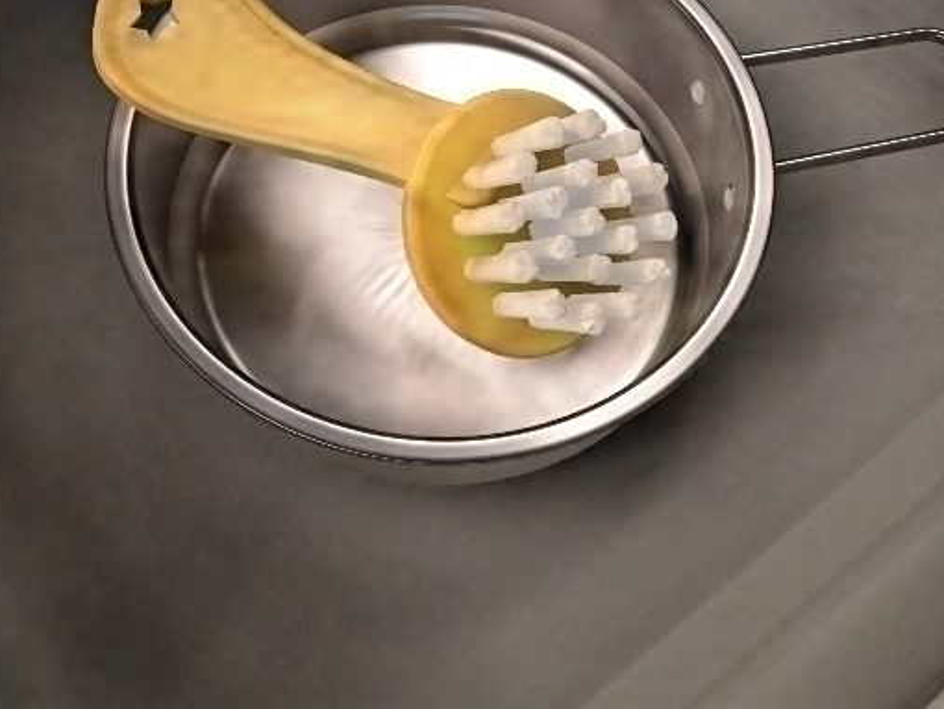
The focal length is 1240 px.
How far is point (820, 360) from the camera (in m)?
0.201
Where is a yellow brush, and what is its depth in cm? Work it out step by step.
Pixel: (552, 256)
Edge pixels: (92, 29), (660, 284)
Size in pixels = √((660 − 92)² + (284 − 29)²) = 623 px
Actual size ≈ 9.2 cm
Depth = focal length × actual size ÷ size in pixels = 1240 × 9.2 ÷ 623 = 18.3 cm
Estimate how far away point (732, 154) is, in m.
0.192
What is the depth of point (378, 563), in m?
0.182
